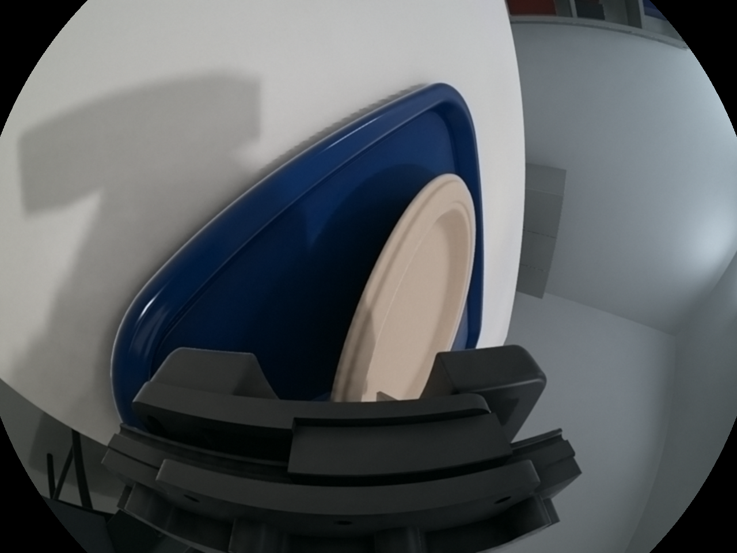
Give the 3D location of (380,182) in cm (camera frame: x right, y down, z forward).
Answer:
(0.7, -5.4, 15.0)

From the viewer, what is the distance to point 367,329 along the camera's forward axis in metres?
0.096

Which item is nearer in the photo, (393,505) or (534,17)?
(393,505)

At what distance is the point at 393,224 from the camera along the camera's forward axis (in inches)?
6.72

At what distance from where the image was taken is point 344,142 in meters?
0.102

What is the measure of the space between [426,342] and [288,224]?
0.625 ft

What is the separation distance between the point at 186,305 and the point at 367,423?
85 mm

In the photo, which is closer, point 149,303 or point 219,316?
point 149,303

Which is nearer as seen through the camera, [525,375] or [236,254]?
[525,375]

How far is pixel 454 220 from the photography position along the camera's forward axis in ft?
0.632

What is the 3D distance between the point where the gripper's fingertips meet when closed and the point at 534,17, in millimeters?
1897

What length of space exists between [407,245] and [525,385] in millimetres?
75

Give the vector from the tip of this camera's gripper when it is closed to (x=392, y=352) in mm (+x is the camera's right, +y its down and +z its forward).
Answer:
(24, -19, 32)

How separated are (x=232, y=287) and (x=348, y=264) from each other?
66mm

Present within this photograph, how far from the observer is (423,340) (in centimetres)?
24.1

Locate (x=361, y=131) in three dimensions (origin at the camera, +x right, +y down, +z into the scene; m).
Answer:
(-0.003, -0.063, 0.107)

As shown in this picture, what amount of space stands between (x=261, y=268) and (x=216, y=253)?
0.032m

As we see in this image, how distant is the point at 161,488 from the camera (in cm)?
2.3

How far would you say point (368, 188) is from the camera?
14.4cm

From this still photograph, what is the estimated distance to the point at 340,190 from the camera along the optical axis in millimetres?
128

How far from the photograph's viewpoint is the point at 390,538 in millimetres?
23

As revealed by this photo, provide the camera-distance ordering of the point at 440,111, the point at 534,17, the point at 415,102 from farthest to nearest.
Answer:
the point at 534,17
the point at 440,111
the point at 415,102

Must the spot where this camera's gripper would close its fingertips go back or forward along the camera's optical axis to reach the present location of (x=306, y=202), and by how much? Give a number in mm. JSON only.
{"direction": "back", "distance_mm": 32}

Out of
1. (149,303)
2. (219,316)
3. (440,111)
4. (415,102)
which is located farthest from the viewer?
(440,111)

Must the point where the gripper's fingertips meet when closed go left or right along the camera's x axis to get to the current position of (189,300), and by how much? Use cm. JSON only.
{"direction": "left", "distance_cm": 5.8}

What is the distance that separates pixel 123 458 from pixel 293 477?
32 millimetres

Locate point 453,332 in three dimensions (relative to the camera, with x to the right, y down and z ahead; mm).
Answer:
(90, 59, 276)
